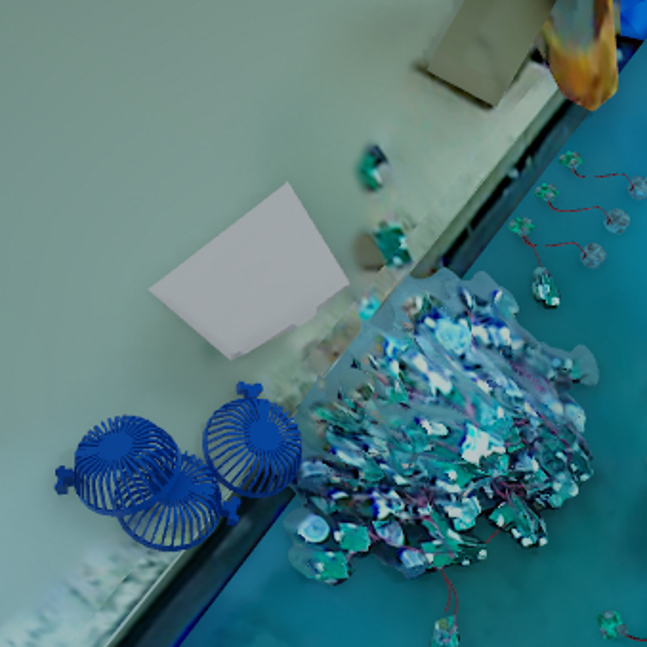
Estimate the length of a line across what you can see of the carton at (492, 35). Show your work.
Actual span ≈ 8.6 cm
Edges: (455, 15), (526, 54)
Span in the image = √((526 − 455)² + (54 − 15)²) = 81 px
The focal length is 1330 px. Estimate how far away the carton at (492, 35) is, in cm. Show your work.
Depth = focal length × actual span / span in the image = 1330 × 8.6 / 81 = 141.2 cm
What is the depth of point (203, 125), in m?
1.28
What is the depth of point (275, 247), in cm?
121.3
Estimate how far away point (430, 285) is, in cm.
127.3
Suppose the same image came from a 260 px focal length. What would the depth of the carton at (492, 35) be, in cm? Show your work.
Depth = focal length × actual span / span in the image = 260 × 8.6 / 81 = 27.6 cm
